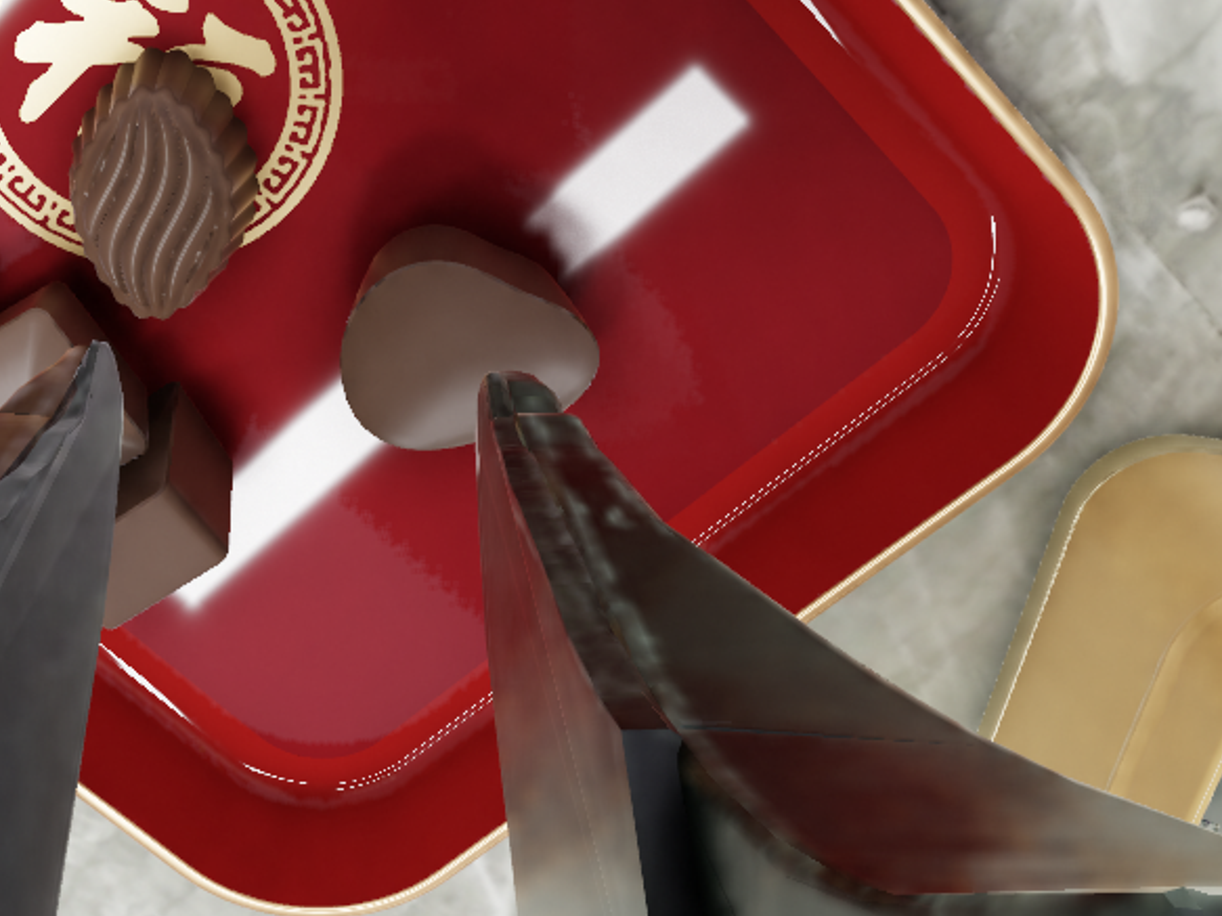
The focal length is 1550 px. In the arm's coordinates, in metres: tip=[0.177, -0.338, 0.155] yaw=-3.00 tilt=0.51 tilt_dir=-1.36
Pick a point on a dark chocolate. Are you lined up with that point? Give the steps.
Dark chocolate: pixel (158, 237)
Where the gripper would land: (331, 74)
Gap right in the image ≈ -0.023 m
Gap up in the image ≈ -0.019 m
Image right, in the arm's axes = (cos(yaw), sin(yaw)) = (cos(-3.00), sin(-3.00)) = (-0.990, -0.141)
Image up, in the arm's axes = (-sin(yaw), cos(yaw)) = (0.141, -0.990)
Move = gap right × image right + gap up × image up = -0.023 × (-0.990, -0.141) + (-0.019) × (0.141, -0.990) = (0.020, 0.022) m
Target = tip + move = (0.177, -0.338) + (0.020, 0.022) = (0.197, -0.316) m
Distance to move = √(0.020² + 0.022²) = 0.030 m
Lined up (within 0.02 m)? 0.030 ≥ 0.02, so no
